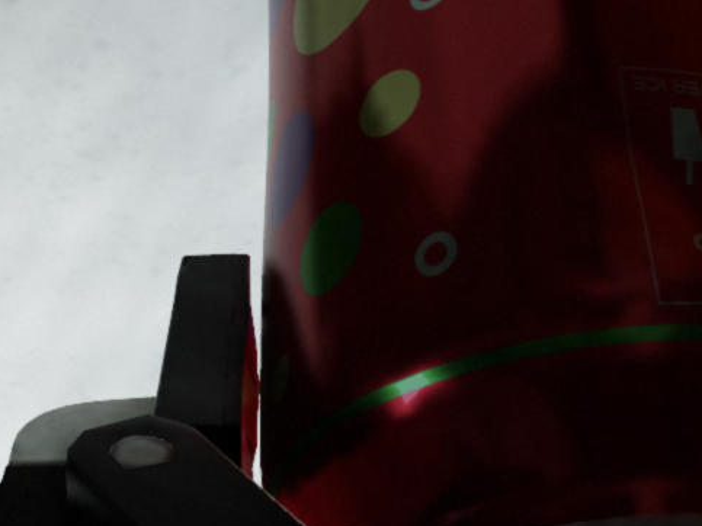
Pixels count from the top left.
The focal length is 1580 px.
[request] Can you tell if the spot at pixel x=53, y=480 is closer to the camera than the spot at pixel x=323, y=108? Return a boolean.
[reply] True
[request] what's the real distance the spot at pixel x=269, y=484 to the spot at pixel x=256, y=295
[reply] About 232 mm
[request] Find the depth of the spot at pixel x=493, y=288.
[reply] About 127 mm
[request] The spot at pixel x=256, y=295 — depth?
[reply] About 376 mm
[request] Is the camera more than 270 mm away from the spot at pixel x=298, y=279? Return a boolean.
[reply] False
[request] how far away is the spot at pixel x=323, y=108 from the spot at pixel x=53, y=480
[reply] About 46 mm
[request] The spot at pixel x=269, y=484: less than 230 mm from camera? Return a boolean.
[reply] True
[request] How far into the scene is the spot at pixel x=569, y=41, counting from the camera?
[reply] About 137 mm
